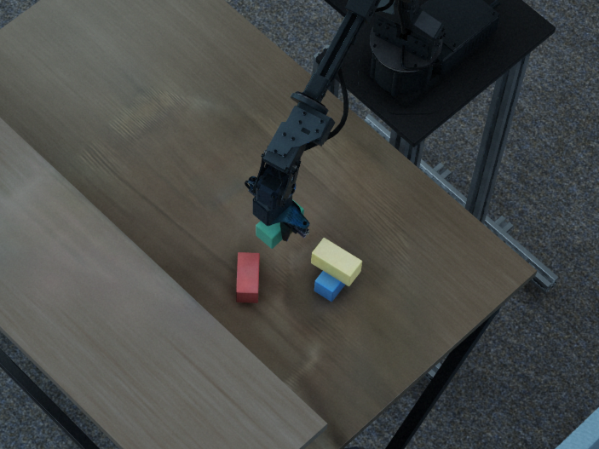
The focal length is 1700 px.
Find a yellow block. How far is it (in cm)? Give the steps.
Location: (336, 261)
Edge pixels: (315, 248), (357, 275)
Size in the image = sqrt((357 - 315)**2 + (275 - 248)**2) = 50 px
True size ~ 6.6 cm
Depth = focal length * true size / size in the image = 1700 * 6.6 / 50 = 224.4 cm
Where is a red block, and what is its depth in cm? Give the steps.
Location: (249, 291)
Edge pixels: (246, 302), (248, 253)
Size in the image = sqrt((248 - 246)**2 + (302 - 253)**2) = 49 px
True size ~ 6.6 cm
Depth = focal length * true size / size in the image = 1700 * 6.6 / 49 = 229.0 cm
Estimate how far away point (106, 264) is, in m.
2.15
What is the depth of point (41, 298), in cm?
212.3
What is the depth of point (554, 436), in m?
3.00
